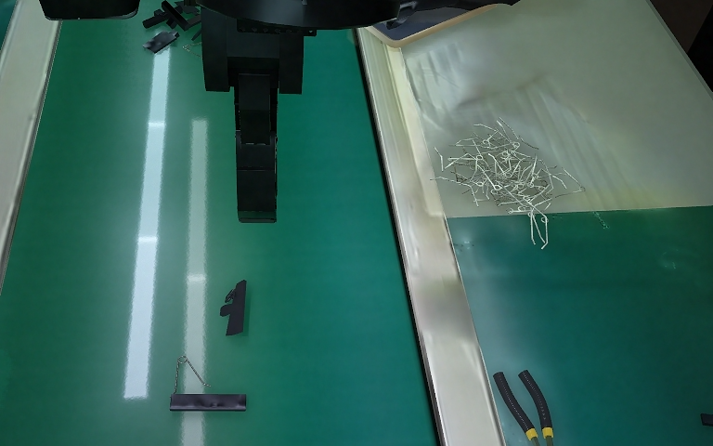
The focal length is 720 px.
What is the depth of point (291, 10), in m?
0.24
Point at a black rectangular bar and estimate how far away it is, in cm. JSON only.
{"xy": [194, 400], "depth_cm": 46.8}
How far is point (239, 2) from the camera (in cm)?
23.9
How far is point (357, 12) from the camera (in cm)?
24.3
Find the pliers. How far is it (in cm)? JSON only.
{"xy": [518, 410], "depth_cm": 47.8}
